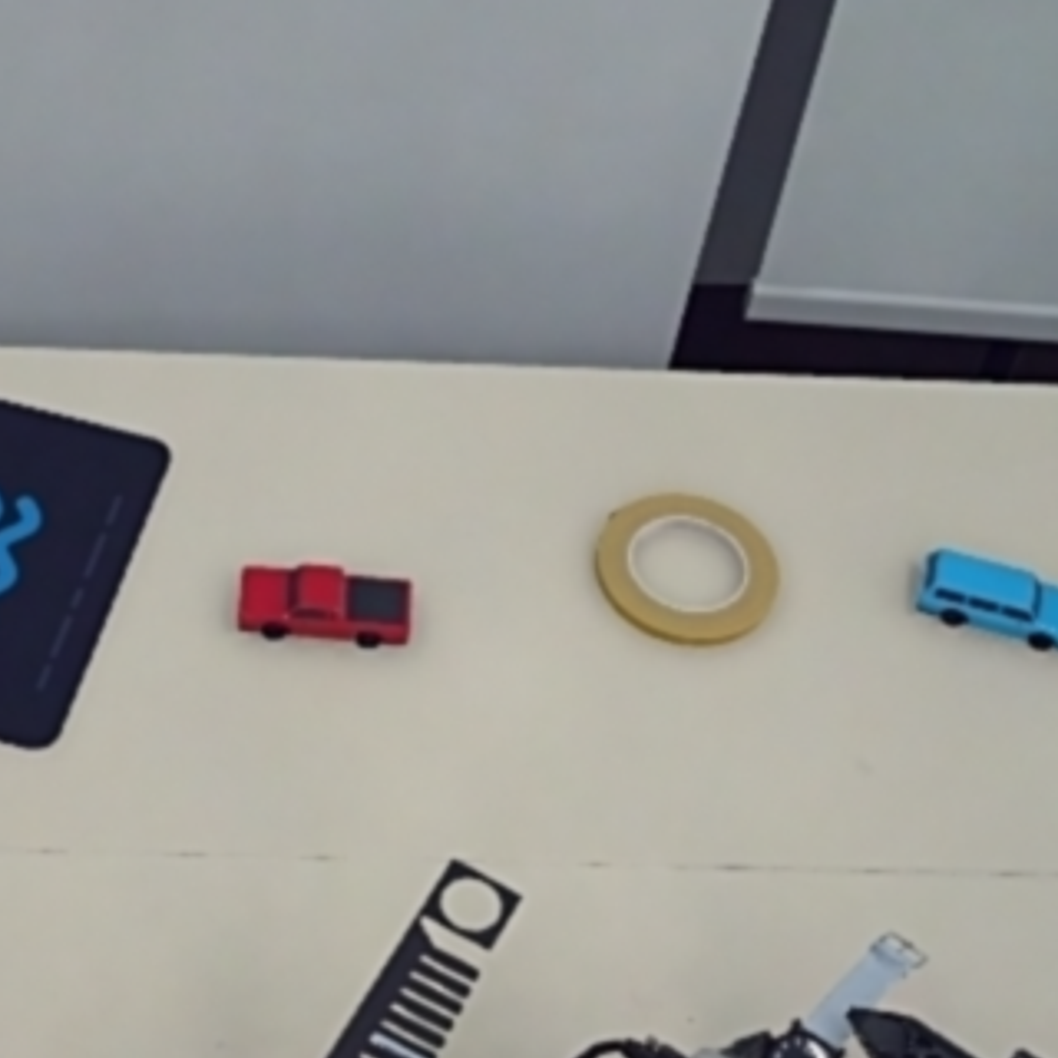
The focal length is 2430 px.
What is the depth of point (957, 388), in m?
1.687
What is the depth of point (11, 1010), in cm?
132.8
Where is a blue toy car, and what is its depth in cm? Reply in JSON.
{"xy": [960, 583], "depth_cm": 153.2}
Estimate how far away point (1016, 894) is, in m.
1.421
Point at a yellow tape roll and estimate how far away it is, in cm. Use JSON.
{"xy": [758, 570], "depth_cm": 155.4}
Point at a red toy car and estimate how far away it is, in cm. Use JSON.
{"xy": [312, 610], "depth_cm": 148.4}
